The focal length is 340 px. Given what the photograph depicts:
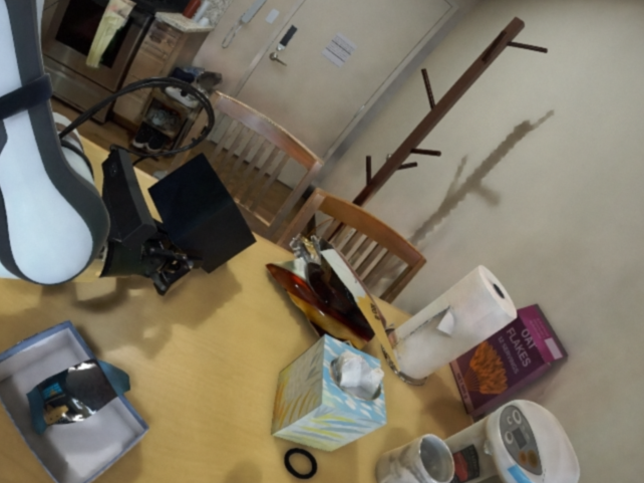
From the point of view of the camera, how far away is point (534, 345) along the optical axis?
0.695 meters

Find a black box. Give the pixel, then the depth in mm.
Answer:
(198,219), 466 mm

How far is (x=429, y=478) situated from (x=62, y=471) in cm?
48.8

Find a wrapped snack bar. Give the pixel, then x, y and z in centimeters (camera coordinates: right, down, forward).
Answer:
(60,399), at (-27.4, 15.9, 24.8)

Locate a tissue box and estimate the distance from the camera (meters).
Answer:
(320,380), 0.410 meters

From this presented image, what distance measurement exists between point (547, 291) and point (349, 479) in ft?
2.372

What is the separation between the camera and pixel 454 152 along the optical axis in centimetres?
148.7

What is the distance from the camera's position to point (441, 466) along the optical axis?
18.26 inches

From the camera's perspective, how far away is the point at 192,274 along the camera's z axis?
56.7cm

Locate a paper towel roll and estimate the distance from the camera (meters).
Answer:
(442, 342), 0.661 meters

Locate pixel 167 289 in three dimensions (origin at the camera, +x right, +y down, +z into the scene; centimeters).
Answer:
(-20.2, 6.1, 40.4)

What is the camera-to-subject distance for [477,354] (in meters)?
0.830

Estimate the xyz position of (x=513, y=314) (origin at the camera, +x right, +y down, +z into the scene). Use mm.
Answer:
(397, 152, 611)

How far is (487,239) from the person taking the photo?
1.081 meters

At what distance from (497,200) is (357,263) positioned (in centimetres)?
84.5

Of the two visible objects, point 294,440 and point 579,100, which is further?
point 579,100

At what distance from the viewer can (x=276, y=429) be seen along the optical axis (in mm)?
429

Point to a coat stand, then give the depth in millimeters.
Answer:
[377,183], 1292 millimeters

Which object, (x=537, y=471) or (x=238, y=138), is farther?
(x=238, y=138)

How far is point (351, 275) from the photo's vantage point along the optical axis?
0.623 meters

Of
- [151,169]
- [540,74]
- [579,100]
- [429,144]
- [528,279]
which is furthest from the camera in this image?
[151,169]

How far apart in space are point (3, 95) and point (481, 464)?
72.1 centimetres
